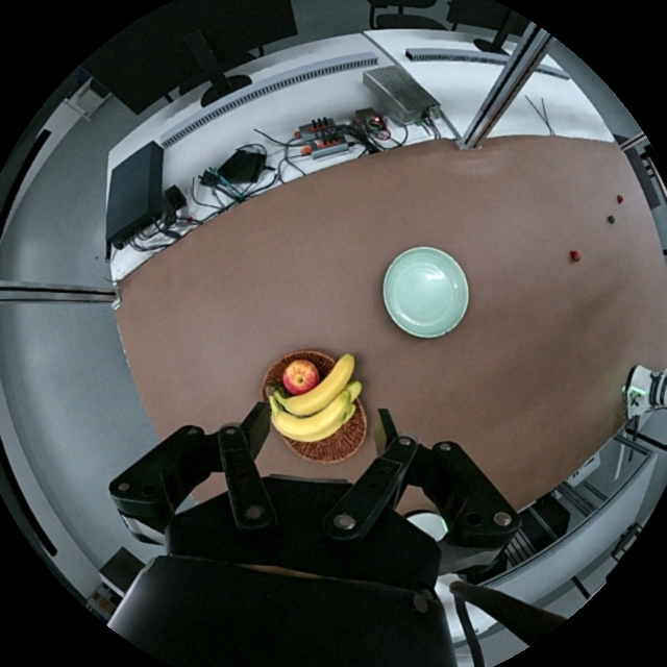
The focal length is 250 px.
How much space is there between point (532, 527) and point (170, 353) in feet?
6.765

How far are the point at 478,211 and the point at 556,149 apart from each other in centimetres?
54.0

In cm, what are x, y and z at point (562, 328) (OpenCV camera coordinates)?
(66.1, -1.4, 52.8)

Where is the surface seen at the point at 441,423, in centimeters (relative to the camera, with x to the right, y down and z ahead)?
(26.7, 22.3, 56.6)

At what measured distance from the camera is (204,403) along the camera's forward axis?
60.2 centimetres

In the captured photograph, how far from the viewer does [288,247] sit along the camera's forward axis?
56.4 centimetres

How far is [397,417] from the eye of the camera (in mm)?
572

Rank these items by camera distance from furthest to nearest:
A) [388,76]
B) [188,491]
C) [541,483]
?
[541,483]
[388,76]
[188,491]

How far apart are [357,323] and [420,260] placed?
205mm

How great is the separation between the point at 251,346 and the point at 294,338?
107 millimetres

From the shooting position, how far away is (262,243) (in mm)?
567

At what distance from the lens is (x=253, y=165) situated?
53.6 cm

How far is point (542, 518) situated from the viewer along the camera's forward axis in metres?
0.916

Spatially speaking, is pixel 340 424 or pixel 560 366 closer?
pixel 340 424

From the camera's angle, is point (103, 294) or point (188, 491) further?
point (103, 294)

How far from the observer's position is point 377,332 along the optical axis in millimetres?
563

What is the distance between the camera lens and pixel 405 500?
0.585 m
